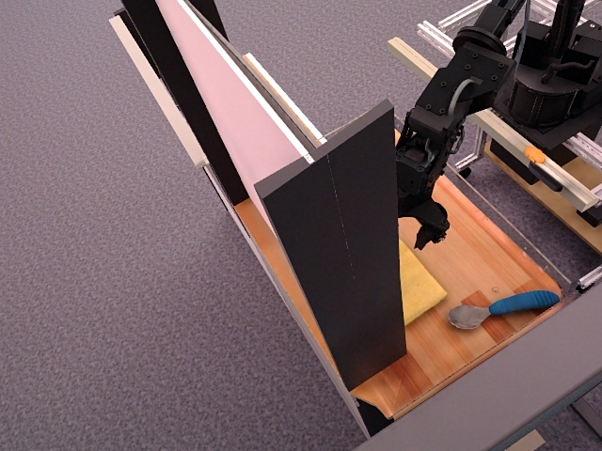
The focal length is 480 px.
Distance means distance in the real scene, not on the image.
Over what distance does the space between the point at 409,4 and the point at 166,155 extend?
3.674 ft

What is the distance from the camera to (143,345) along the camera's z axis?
4.356 feet

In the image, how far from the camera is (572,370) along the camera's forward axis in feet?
1.01

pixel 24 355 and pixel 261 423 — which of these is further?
pixel 24 355

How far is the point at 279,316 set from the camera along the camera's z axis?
1.30 metres

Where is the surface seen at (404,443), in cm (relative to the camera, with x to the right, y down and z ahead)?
(6.6, 13.8, 30.3)

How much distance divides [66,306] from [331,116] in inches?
41.04

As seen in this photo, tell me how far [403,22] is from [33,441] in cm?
183.1

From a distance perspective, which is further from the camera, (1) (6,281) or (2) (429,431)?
(1) (6,281)

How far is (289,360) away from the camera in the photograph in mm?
1228

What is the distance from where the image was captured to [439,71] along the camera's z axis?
0.41 m

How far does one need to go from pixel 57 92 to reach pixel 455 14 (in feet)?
5.66

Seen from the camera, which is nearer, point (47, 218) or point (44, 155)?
point (47, 218)

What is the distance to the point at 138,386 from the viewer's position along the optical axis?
4.156 feet

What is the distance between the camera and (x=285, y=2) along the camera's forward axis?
205.5 cm

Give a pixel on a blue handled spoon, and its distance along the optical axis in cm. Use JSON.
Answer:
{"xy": [471, 318], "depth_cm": 59.5}

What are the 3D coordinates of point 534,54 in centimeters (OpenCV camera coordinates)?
(32.2, -23.6, 65.9)

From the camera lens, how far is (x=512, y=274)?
0.62 m
